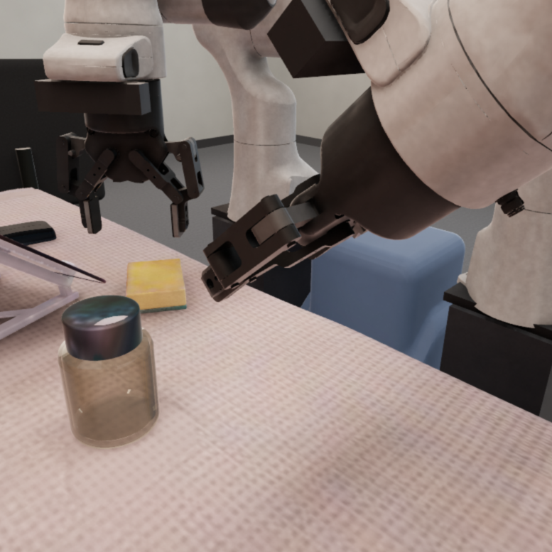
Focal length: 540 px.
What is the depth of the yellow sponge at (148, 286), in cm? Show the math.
Real size ≈ 6.9 cm
Edge pixels: (126, 288), (184, 283)
Size in the image = sqrt((184 - 126)^2 + (288 - 283)^2) = 58 px
Distance = focal length * real size / size in the image = 540 * 6.9 / 58 = 64.2 cm
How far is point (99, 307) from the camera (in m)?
0.439
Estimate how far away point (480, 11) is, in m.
0.194
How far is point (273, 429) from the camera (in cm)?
47.8
